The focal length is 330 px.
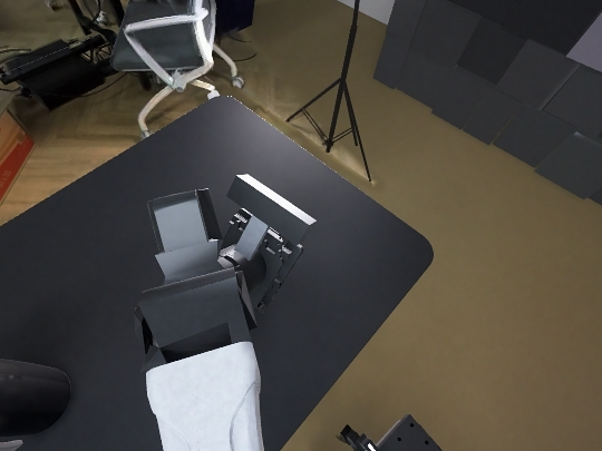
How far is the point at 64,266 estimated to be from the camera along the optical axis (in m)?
0.621

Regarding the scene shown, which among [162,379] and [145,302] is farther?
[145,302]

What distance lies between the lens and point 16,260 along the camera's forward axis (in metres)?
0.620

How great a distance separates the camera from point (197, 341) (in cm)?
20.9

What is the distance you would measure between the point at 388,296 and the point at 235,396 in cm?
50.5

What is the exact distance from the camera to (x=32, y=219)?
66.5 cm

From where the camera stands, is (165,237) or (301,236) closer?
(165,237)

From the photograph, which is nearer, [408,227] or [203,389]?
[203,389]

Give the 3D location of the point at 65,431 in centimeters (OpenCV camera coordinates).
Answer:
(-36.5, 31.9, 49.3)

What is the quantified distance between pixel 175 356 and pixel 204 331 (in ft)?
0.116

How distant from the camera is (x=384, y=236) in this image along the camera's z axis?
0.710 m

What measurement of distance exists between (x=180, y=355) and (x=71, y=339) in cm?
47.9

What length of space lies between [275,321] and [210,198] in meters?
0.368

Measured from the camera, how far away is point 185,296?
0.219 meters

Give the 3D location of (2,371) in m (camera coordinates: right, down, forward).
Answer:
(-0.375, 0.183, 0.396)

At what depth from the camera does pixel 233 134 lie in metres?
0.824

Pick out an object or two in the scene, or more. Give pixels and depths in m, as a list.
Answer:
- dark cylindrical container [17,398]: 0.407 m

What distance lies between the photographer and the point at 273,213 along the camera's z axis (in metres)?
0.325
